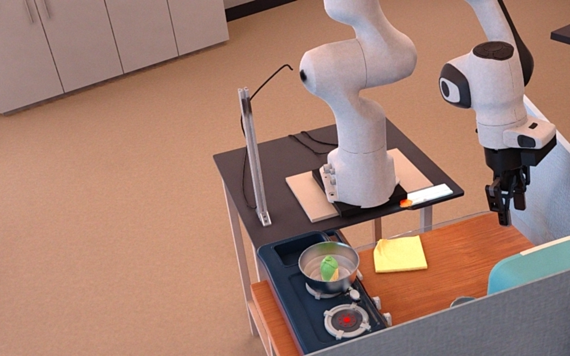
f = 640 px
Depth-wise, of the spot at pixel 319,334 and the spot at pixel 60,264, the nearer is the spot at pixel 319,334.
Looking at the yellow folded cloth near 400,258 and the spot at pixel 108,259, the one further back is the spot at pixel 108,259.
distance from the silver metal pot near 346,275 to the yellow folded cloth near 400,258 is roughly 0.16 m
